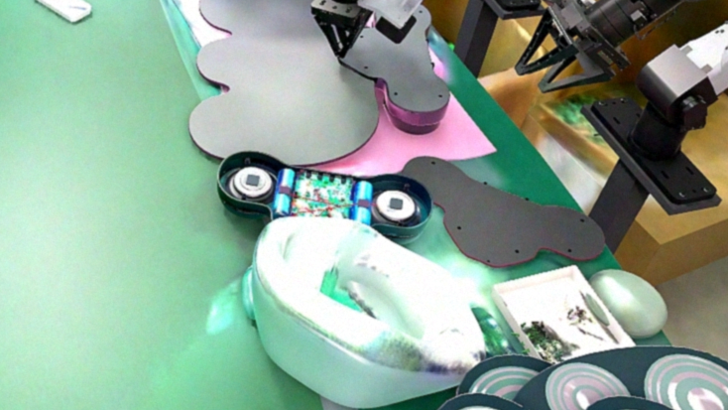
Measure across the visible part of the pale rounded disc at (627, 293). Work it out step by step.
Actual size ≈ 9.0 cm
Endpoints: (609, 269), (657, 332)
Size in the image = √((657 − 609)² + (332 − 269)²) = 79 px
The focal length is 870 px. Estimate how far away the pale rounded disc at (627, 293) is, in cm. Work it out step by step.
Depth = focal length × actual size ÷ size in the image = 870 × 9.0 ÷ 79 = 99.1 cm
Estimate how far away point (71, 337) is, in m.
0.92
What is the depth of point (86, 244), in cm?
101.1
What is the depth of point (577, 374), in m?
0.81
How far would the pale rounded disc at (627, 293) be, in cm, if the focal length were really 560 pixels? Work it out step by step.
Depth = focal length × actual size ÷ size in the image = 560 × 9.0 ÷ 79 = 63.8 cm
